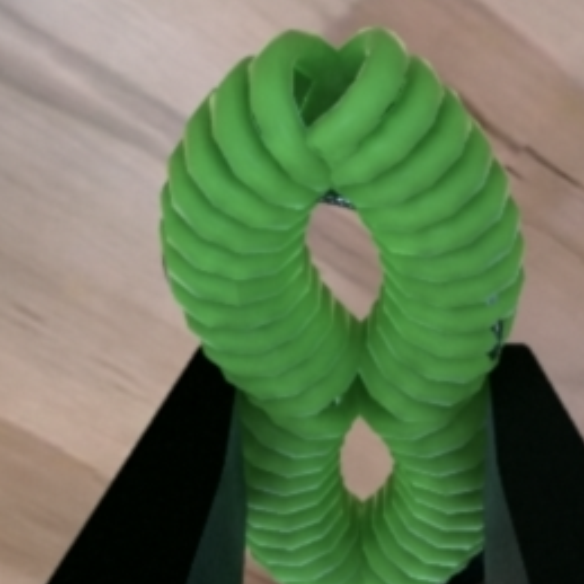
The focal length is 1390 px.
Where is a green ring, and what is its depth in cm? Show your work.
Pixel: (467, 244)
Opposite edges: (212, 359), (522, 266)
Apparent size = sqrt((522 - 212)^2 + (359 - 266)^2) = 324 px
Physical size: about 2.4 cm
Distance from the camera = focal length * physical size / apparent size = 1390 * 2.4 / 324 = 10.3 cm
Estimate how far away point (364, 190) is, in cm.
9.0
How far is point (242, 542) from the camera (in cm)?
11.2
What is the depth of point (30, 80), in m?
0.22
